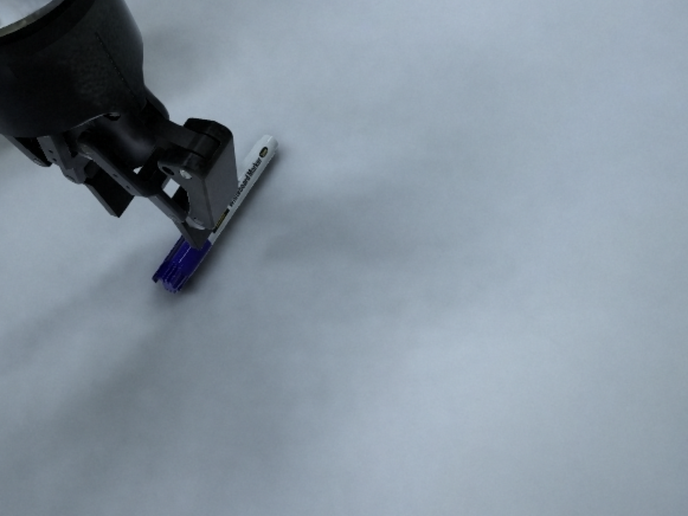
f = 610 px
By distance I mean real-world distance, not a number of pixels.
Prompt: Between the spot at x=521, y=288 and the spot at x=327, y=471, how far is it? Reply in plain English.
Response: I get 0.155 m.

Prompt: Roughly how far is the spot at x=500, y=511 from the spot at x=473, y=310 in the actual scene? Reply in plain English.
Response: It comes to 0.110 m.

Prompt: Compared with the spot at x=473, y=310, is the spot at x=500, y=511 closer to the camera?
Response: Yes.

